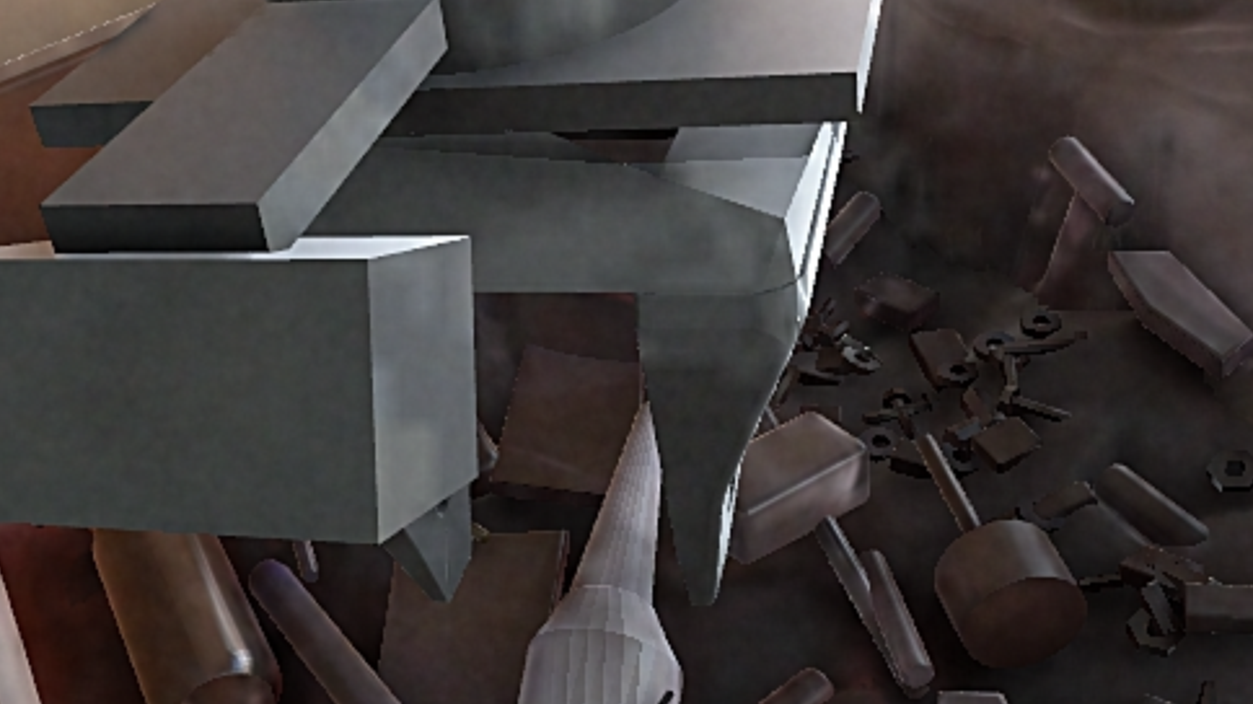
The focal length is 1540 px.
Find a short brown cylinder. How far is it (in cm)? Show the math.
Location: (1031, 604)
Edge pixels: (934, 576), (1024, 522)
Span in pixels = √((1024 - 934)² + (576 - 522)²) = 105 px
Physical span ≈ 1.7 cm
Distance from the camera = focal length × physical span / span in pixels = 1540 × 1.7 / 105 = 24.9 cm
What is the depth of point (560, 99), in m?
0.17
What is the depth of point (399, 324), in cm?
12.2
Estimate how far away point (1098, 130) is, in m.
0.33
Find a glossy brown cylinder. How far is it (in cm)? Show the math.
Location: (208, 648)
Edge pixels: (126, 650), (250, 605)
Span in pixels = √((250 - 126)² + (650 - 605)²) = 132 px
Physical span ≈ 2.6 cm
Distance from the camera = focal length × physical span / span in pixels = 1540 × 2.6 / 132 = 30.3 cm
